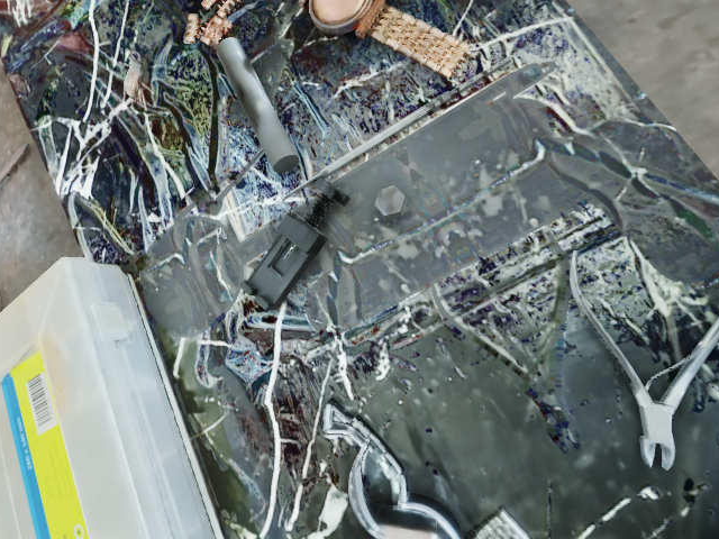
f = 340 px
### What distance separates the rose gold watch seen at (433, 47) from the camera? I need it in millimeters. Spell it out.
one hundred ninety-four millimetres

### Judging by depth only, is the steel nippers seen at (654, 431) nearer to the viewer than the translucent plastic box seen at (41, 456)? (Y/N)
Y

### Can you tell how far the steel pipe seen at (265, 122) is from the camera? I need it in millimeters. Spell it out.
one hundred ninety-nine millimetres

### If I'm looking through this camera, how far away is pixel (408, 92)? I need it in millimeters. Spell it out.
one hundred ninety-nine millimetres

